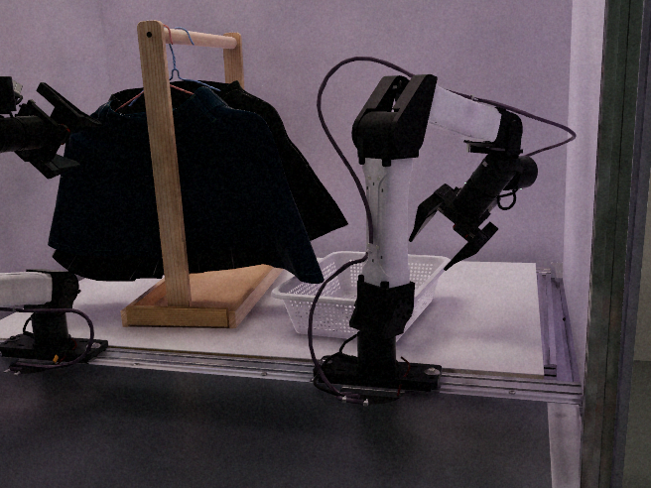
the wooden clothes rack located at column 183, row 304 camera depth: 141 cm
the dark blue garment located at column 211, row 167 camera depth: 137 cm
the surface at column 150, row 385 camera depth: 114 cm
